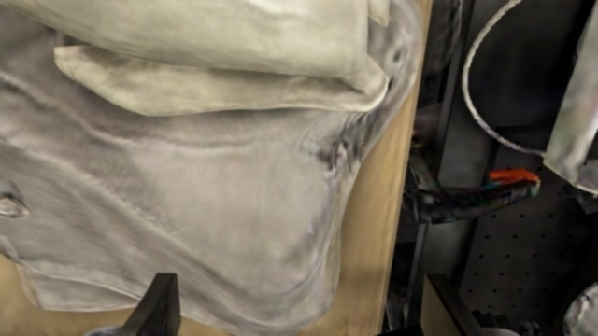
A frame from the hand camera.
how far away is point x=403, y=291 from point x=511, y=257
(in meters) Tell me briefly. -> roughly 0.146 m
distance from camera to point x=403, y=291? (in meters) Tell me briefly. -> 0.512 m from the camera.
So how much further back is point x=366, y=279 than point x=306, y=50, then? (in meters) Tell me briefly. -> Approximately 0.148 m.
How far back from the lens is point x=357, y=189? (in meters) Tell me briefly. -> 0.229 m, roughly.
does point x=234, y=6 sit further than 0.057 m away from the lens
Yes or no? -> yes
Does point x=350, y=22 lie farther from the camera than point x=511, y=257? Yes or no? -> no
